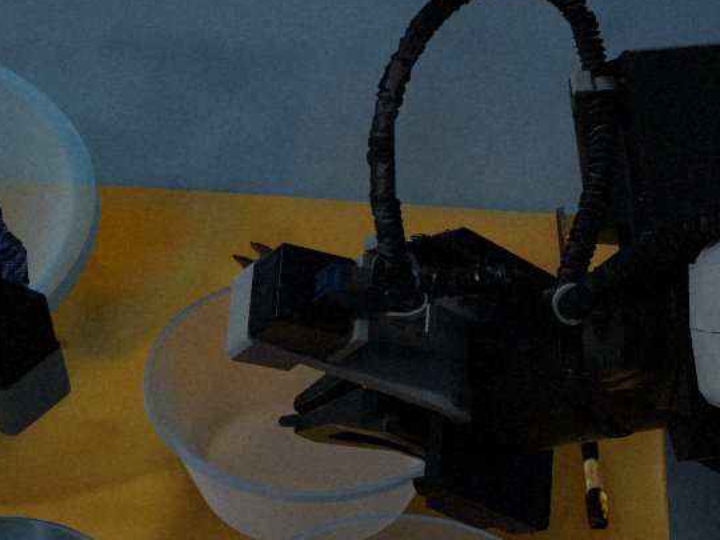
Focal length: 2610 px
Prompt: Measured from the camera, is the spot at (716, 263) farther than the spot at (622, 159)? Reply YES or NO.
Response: NO

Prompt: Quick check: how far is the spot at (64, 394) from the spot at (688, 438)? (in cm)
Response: Around 23.0 cm

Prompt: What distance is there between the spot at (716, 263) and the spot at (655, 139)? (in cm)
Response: Around 10.7 cm

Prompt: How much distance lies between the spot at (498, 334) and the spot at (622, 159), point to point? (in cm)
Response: Around 8.2 cm

